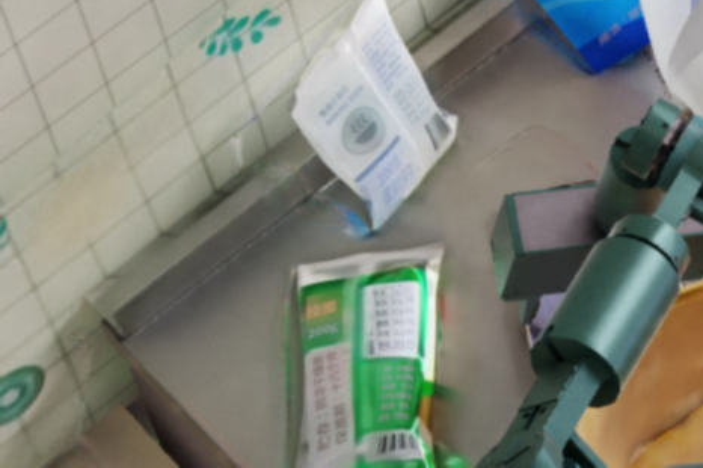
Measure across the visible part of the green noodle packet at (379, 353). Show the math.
Real span ≈ 9.6 cm
Edge pixels: (303, 353), (440, 354)
Apparent span = √((440 - 303)² + (354 - 353)²) = 137 px
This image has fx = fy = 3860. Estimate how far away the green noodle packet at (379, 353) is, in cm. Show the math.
Distance from the camera = focal length · real span / apparent span = 3860 · 9.6 / 137 = 270.5 cm
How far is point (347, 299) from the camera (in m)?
2.72
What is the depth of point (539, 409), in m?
2.30
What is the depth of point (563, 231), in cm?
253.3
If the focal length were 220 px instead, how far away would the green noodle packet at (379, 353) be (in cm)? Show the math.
Distance from the camera = focal length · real span / apparent span = 220 · 9.6 / 137 = 15.4 cm
